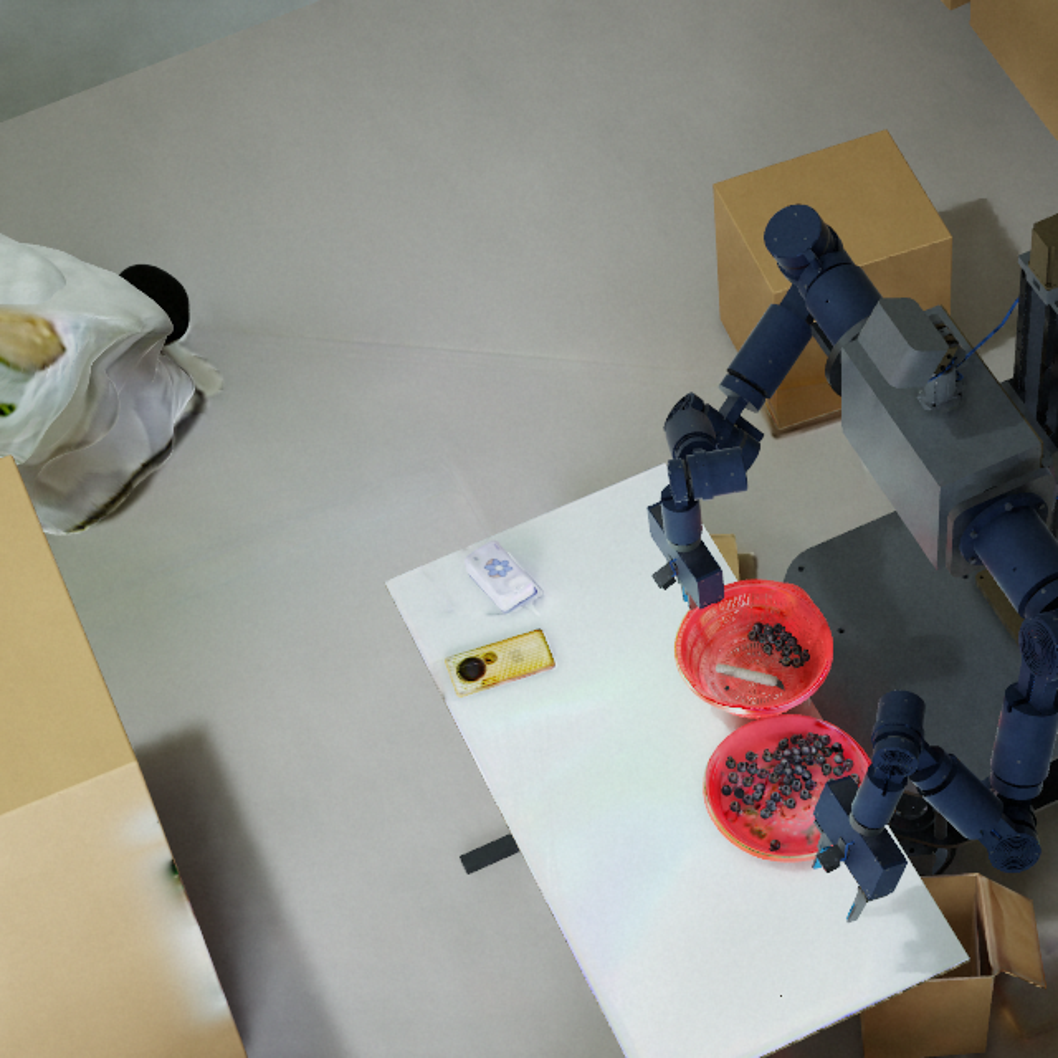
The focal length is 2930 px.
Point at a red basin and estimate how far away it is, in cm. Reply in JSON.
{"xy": [736, 819], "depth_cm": 443.8}
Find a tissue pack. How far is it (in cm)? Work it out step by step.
Location: (516, 592)
Edges: (476, 550), (523, 603)
Size in the image = sqrt((523 - 476)^2 + (603 - 550)^2) = 71 px
Real size: about 11.5 cm
Depth = focal length * real size / size in the image = 2930 * 11.5 / 71 = 474.6 cm
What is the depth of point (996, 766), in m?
4.11
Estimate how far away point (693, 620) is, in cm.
456.8
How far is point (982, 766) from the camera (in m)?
4.58
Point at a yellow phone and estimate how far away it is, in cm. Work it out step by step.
Location: (485, 675)
Edges: (449, 678), (548, 647)
Size in the image = sqrt((548 - 449)^2 + (678 - 647)^2) = 104 px
Real size: about 16.5 cm
Depth = focal length * real size / size in the image = 2930 * 16.5 / 104 = 464.9 cm
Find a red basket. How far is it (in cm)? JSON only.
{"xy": [691, 640], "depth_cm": 457.5}
